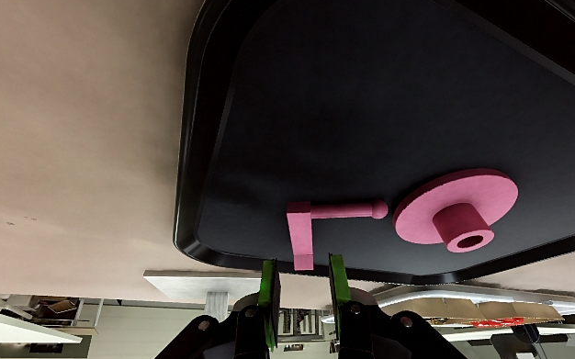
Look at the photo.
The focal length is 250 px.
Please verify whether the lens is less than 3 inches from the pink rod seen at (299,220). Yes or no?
No
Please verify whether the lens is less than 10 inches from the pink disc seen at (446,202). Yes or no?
Yes
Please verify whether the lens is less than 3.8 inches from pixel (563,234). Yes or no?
No
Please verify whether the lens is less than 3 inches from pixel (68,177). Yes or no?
No
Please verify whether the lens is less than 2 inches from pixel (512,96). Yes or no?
No
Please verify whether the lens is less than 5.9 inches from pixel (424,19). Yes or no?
Yes
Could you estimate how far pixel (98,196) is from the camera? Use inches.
6.5 inches
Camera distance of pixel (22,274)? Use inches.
12.1 inches
